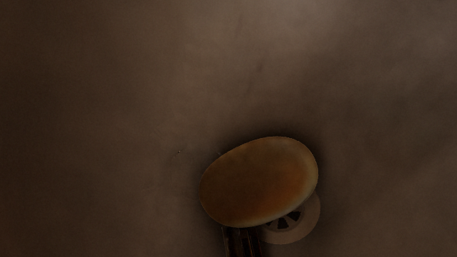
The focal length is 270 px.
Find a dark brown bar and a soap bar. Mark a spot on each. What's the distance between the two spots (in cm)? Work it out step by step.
Dark brown bar: pixel (231, 235), depth ≈ 18.8 cm
Soap bar: pixel (247, 171), depth ≈ 16.3 cm
Difference across the image ≈ 4.5 cm
Depth difference = 18.8 - 16.3 = 2.5 cm
Straight-line distance = √(difference across the image² + depth difference²) = √(4.5² + 2.5²) = 5.1 cm
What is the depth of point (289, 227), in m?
0.196
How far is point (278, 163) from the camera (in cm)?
16.1
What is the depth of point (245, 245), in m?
0.189
